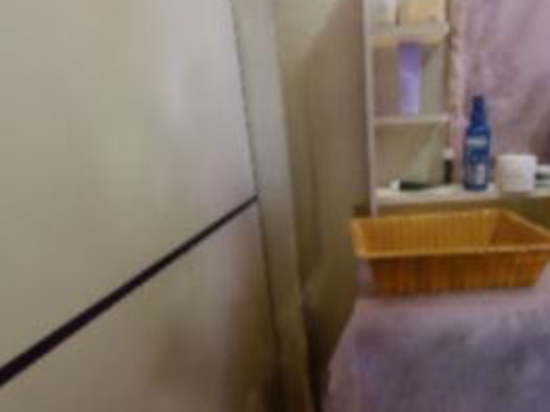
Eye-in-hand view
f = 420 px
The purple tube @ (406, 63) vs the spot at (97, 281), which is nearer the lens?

spot at (97, 281)

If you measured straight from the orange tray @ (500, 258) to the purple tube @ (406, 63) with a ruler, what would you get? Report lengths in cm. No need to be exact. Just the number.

36

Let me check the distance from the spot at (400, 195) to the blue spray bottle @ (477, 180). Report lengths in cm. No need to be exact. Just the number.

13

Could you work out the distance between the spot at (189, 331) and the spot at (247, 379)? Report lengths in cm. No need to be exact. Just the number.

23

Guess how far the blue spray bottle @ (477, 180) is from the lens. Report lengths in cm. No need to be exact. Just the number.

67

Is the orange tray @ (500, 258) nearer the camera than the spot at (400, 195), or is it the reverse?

orange tray @ (500, 258)

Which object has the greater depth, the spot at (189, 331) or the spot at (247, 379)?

spot at (247, 379)

